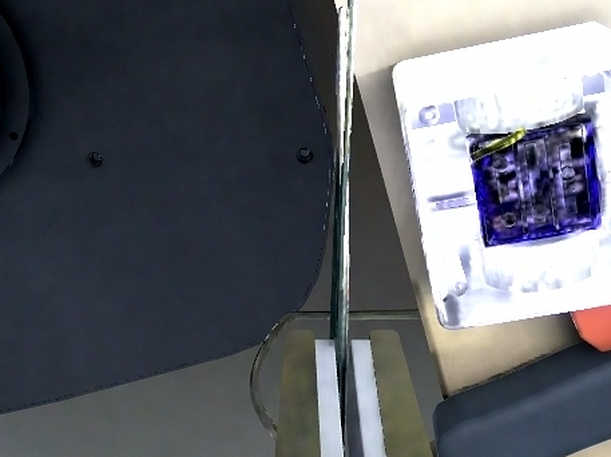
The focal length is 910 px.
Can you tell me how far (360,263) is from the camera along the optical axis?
1157mm

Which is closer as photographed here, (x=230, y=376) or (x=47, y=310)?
(x=47, y=310)

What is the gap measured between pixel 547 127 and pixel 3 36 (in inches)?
19.05

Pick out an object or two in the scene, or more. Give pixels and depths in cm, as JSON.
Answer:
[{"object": "white connector housing", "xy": [583, 143], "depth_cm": 28.7}, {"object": "tweezers", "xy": [340, 341], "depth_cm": 13.5}]

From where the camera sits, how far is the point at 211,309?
73.5 cm

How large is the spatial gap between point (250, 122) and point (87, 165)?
132 mm

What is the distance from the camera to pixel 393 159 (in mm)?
353

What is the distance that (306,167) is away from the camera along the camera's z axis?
691 mm

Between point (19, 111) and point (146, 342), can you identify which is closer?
point (19, 111)

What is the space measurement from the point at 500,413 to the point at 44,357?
50.0 cm

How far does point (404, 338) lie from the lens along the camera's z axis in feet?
3.903

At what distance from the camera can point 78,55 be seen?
0.670 m

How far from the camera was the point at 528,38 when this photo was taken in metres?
0.324

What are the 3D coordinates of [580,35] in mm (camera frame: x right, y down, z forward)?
(92, -65, 308)

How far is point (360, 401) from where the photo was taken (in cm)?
12.6

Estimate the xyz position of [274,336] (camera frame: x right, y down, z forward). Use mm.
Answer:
(-19, 67, 562)

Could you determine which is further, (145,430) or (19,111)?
(145,430)

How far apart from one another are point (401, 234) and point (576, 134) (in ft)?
0.310
